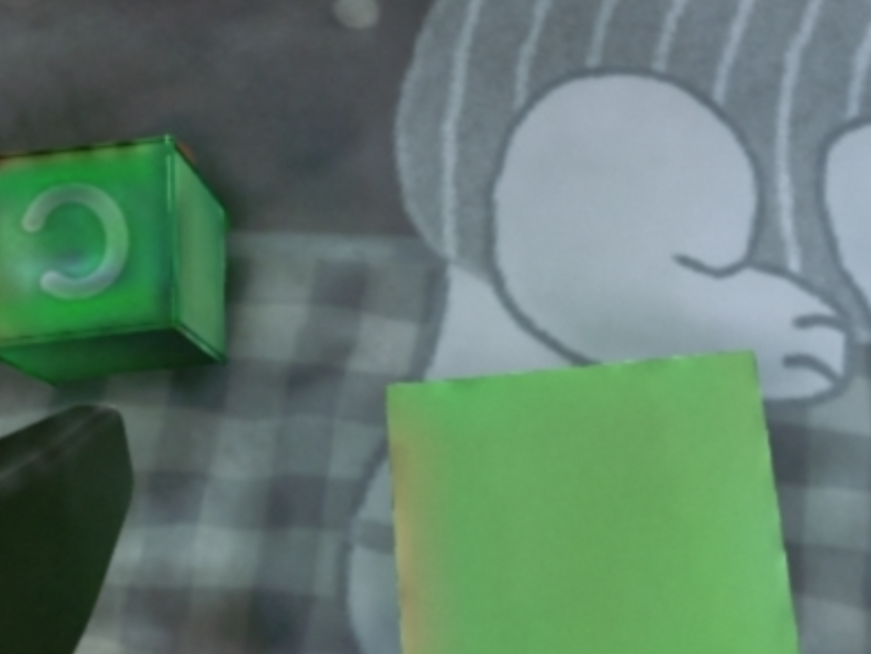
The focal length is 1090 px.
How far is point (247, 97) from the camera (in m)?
0.207
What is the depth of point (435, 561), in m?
0.137
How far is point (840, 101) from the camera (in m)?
0.208
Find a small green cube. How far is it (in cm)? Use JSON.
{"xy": [130, 234], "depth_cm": 16.9}
